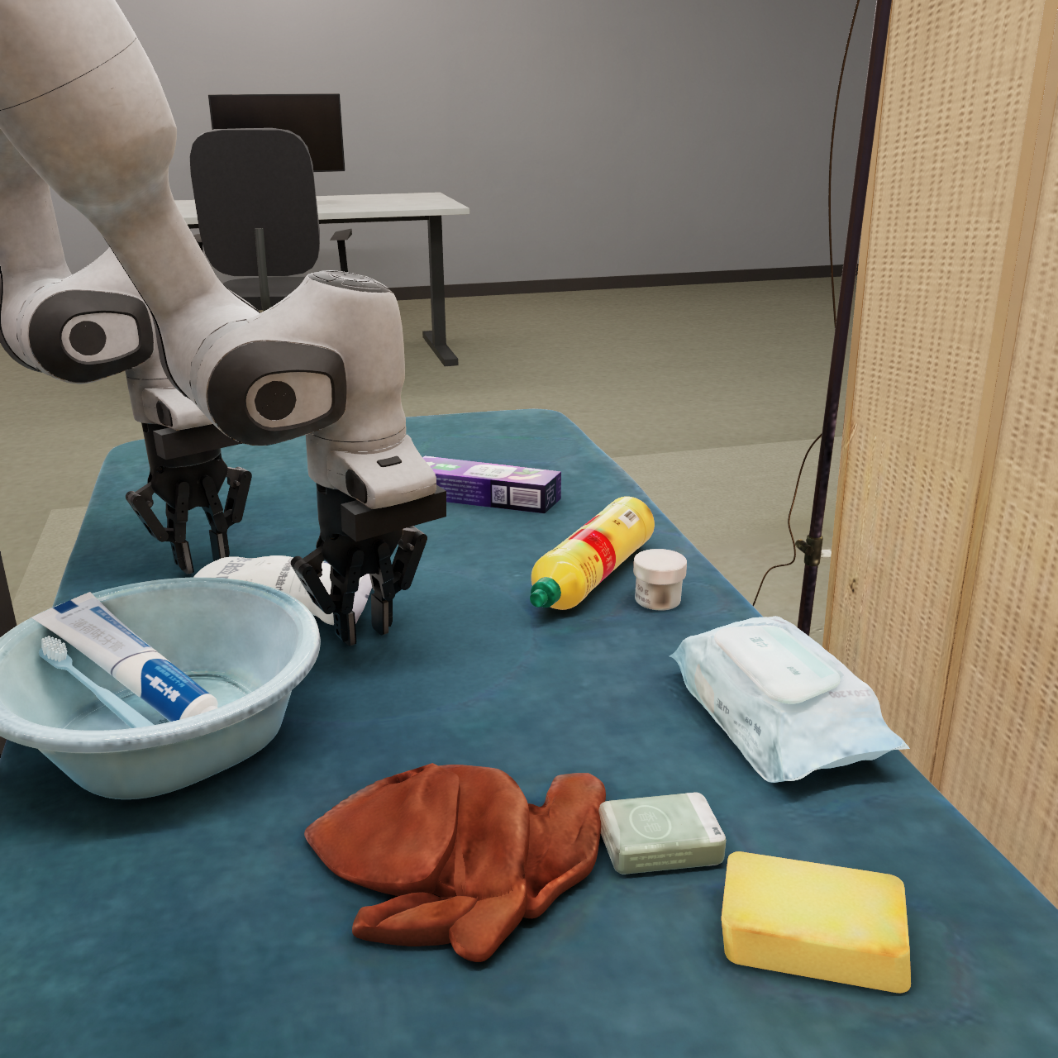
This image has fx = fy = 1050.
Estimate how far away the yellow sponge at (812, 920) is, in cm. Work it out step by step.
Real size ≈ 11.0 cm
Opposite edges: (722, 907), (908, 935)
Size in pixels = √((908 − 722)² + (935 − 907)²) = 188 px
Depth = focal length × real size / size in pixels = 1050 × 11.0 / 188 = 61.4 cm
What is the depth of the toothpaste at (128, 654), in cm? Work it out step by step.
Real size ≈ 4.1 cm
Opposite edges: (113, 676), (141, 638)
Size in pixels = √((141 − 113)² + (676 − 638)²) = 47 px
Depth = focal length × real size / size in pixels = 1050 × 4.1 / 47 = 91.6 cm
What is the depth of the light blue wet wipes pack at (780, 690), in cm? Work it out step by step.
Real size ≈ 15.2 cm
Opposite edges: (726, 625), (843, 765)
Size in pixels = √((843 − 726)² + (765 − 625)²) = 182 px
Depth = focal length × real size / size in pixels = 1050 × 15.2 / 182 = 87.7 cm
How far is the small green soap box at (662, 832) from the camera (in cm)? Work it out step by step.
Real size ≈ 8.2 cm
Opposite edges: (602, 838), (720, 827)
Size in pixels = √((720 − 602)² + (838 − 827)²) = 119 px
Depth = focal length × real size / size in pixels = 1050 × 8.2 / 119 = 72.4 cm
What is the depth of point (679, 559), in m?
1.08
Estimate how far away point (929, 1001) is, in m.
0.62
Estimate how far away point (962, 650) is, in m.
1.76
